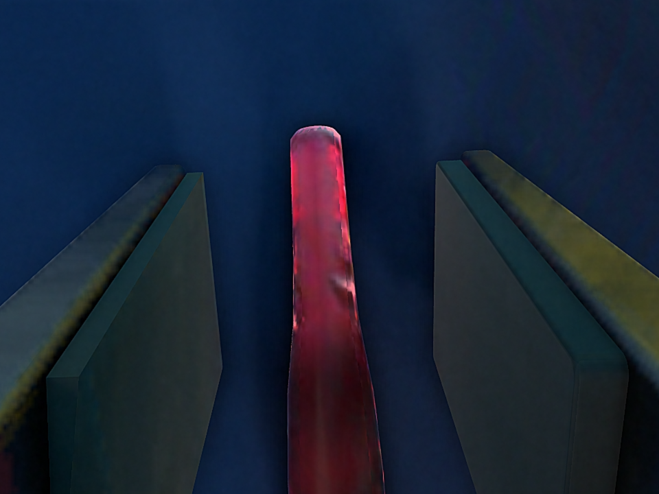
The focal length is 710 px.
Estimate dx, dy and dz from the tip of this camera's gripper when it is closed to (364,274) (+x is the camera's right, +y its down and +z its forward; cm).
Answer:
(0.6, 0.1, 1.4)

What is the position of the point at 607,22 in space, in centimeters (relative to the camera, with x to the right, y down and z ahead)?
(4.1, -3.4, 10.7)

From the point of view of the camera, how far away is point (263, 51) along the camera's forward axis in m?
0.110

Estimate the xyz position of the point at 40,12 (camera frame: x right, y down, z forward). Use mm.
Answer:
(-45, -37, 110)

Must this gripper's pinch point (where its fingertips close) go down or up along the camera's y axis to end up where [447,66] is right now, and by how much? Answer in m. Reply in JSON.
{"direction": "up", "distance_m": 0.030}

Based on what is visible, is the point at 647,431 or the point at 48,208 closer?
the point at 647,431

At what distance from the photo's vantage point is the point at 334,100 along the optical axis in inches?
4.32

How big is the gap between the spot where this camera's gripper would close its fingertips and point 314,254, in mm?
2

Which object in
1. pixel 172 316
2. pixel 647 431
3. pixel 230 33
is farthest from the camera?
pixel 230 33

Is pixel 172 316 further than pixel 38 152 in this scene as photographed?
No

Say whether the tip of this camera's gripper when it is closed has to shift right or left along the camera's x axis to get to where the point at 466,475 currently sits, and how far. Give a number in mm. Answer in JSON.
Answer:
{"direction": "right", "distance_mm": 20}

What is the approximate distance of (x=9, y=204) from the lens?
0.107 m

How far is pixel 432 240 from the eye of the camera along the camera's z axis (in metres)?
0.109

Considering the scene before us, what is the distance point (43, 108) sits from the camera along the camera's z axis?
4.29 inches

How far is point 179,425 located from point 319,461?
0.026 meters

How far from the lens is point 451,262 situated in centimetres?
8.1

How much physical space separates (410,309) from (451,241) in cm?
2.9

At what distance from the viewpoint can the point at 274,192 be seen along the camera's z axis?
0.110 metres

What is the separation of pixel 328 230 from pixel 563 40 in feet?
0.152

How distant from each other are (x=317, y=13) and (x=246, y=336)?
0.050 meters

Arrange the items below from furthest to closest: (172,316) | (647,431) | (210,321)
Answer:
(210,321) > (172,316) > (647,431)

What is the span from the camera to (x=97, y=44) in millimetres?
110

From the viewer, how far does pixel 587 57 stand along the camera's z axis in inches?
4.19

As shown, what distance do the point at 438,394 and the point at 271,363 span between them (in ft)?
0.083

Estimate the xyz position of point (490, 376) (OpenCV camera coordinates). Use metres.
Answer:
(0.014, 0.012, 0.064)

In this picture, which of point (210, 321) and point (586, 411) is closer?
point (586, 411)
